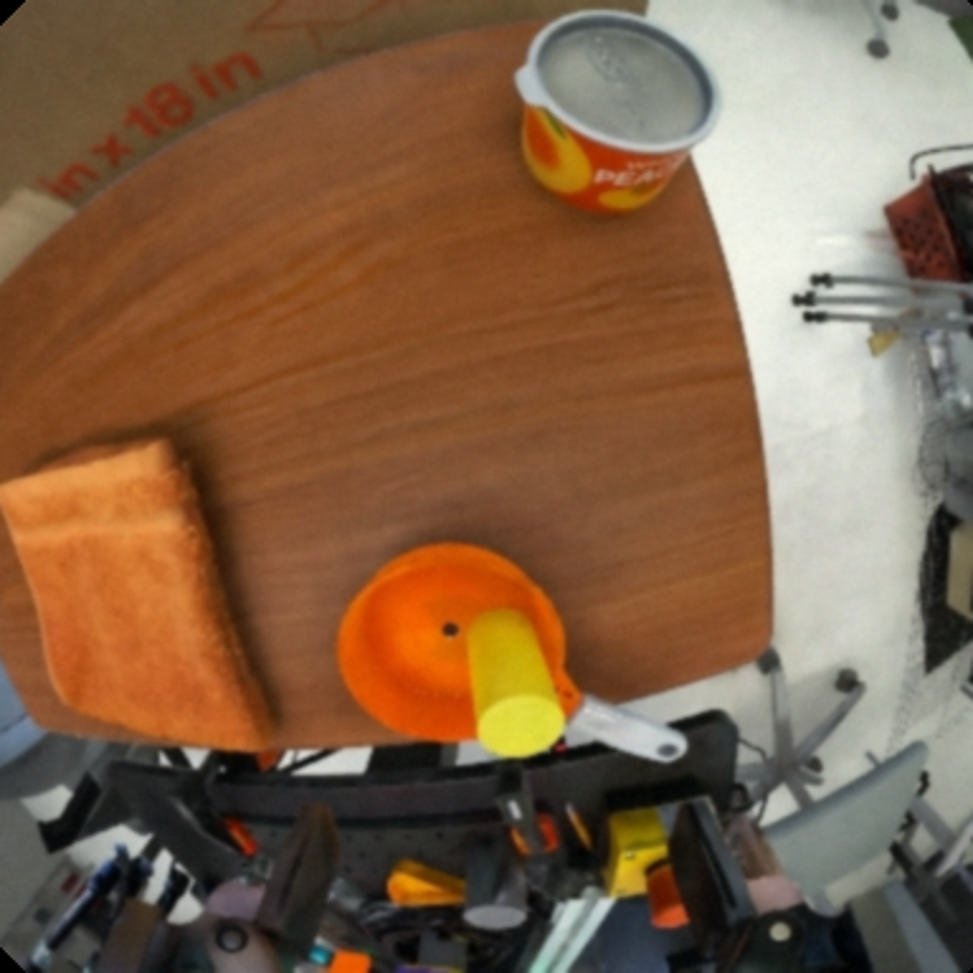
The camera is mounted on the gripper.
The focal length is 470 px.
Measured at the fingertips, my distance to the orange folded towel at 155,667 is 20.2cm.
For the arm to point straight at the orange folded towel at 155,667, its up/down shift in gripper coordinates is 2.7cm down.
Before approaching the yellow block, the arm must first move 0.2cm to the left and 1.3cm up.
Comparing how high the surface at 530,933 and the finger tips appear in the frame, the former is lower.
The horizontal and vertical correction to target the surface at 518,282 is 0.6cm to the right and 15.0cm up.
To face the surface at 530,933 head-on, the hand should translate 3.3cm to the right and 40.1cm down.
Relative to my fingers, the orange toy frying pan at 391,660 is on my left.
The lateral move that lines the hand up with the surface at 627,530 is 5.4cm to the right.
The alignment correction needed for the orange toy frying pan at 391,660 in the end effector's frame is 4.9cm to the left and 1.0cm down.
